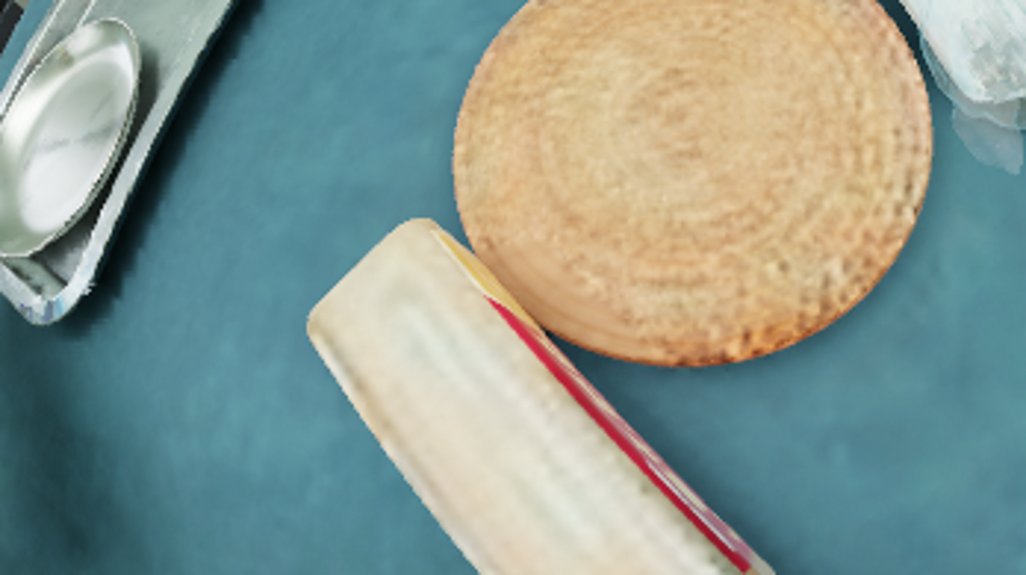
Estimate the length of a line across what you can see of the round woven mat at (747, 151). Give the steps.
Real size ≈ 15.1 cm
Edges: (454, 151), (931, 151)
Apparent size = 931 - 454 = 477 px
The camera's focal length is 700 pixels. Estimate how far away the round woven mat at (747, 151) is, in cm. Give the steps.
Distance from the camera = focal length * real size / apparent size = 700 * 15.1 / 477 = 22.2 cm
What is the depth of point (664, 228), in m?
0.201
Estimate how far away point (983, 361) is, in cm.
17.4
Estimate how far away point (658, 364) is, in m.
0.188
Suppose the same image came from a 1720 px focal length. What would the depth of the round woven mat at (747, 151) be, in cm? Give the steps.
Distance from the camera = focal length * real size / apparent size = 1720 * 15.1 / 477 = 54.4 cm
